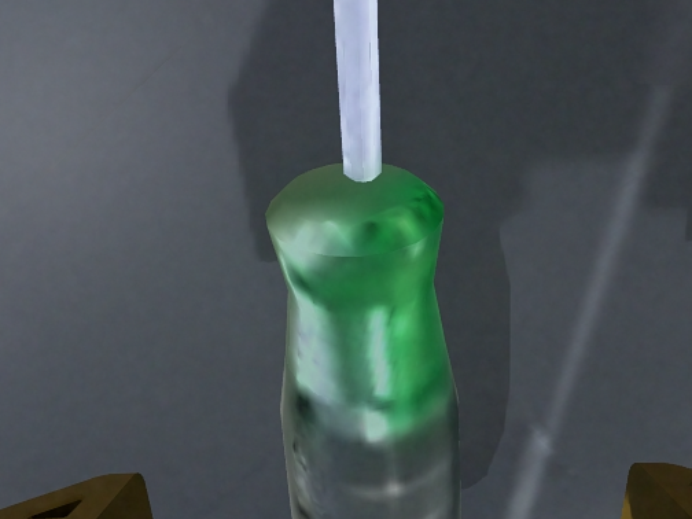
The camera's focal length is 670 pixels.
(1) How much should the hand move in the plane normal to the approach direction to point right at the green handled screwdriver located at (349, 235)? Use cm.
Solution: left: 0.5 centimeters, up: 3.3 centimeters
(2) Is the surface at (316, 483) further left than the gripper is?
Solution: yes
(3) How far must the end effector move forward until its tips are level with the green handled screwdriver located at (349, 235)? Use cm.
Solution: about 1.3 centimeters
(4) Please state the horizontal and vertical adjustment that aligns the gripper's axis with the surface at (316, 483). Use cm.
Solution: left: 1.1 centimeters, down: 1.4 centimeters
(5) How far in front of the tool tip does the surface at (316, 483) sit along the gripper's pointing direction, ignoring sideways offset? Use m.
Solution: about 0.015 meters
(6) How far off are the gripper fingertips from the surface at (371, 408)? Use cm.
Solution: about 1.4 centimeters
